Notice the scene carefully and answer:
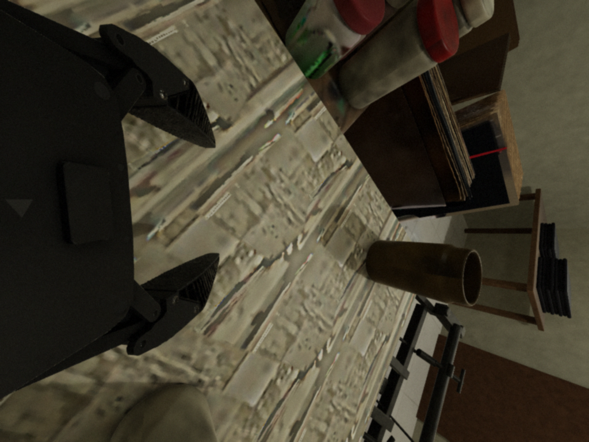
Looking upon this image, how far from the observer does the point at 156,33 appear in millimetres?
206

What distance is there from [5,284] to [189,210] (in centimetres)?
18.9

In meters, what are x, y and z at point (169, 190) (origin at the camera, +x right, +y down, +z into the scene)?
(-0.131, -0.032, 0.211)

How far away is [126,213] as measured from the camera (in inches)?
2.67

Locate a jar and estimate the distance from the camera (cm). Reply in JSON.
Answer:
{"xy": [427, 25], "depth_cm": 27.4}

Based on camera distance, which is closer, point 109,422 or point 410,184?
point 109,422

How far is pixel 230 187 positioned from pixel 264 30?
0.730ft

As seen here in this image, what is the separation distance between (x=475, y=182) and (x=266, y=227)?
1547 mm

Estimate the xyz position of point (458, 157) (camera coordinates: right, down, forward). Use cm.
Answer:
(50.4, -19.3, 61.7)

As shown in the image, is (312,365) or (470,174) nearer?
(312,365)

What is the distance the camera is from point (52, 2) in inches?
6.57

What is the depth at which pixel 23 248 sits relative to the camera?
44 millimetres

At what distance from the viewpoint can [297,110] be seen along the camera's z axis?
0.300m

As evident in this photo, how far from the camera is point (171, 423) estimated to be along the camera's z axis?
16.7 cm

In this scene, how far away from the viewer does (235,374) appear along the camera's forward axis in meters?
0.246

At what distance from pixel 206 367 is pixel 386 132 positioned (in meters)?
0.719

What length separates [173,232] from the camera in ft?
0.697

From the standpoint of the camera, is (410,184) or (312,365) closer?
(312,365)
